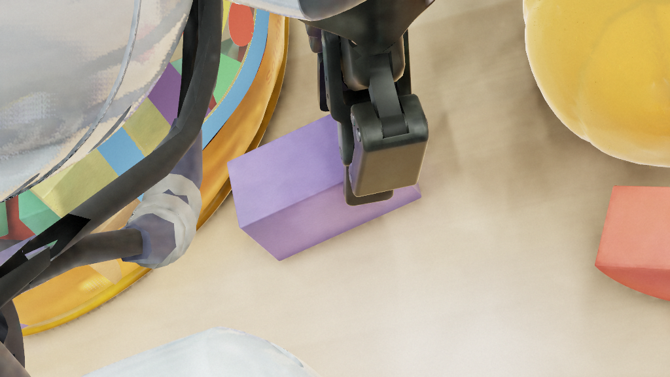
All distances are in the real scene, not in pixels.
line length pixel column 21, row 21 to pixel column 416, row 133: 46.3 centimeters
pixel column 504, row 12 depth from viewpoint: 97.8 centimeters
sensor-to-pixel column 416, row 133 distance: 82.9 centimeters
